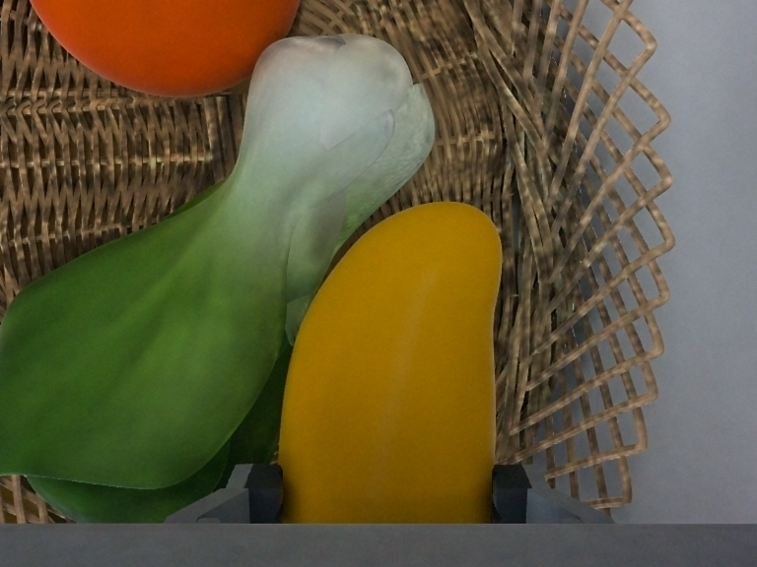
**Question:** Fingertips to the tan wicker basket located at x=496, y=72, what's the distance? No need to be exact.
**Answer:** 13 centimeters

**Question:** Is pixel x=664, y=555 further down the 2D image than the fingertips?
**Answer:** yes

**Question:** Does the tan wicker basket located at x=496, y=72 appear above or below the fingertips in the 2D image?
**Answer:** above

